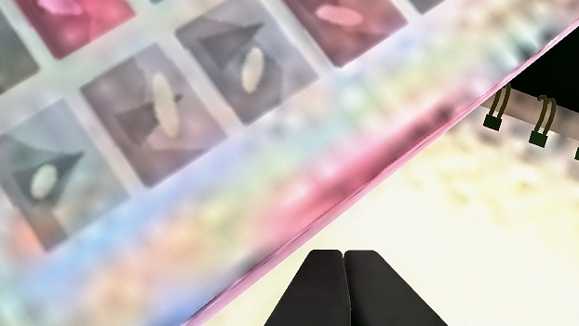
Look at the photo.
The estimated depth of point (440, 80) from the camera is 7.8 centimeters.
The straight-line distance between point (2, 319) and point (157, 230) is 1.9 centimeters.
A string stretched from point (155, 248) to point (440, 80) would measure 4.0 centimeters.
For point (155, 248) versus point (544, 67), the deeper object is point (544, 67).
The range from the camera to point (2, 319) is 6.8 centimeters.
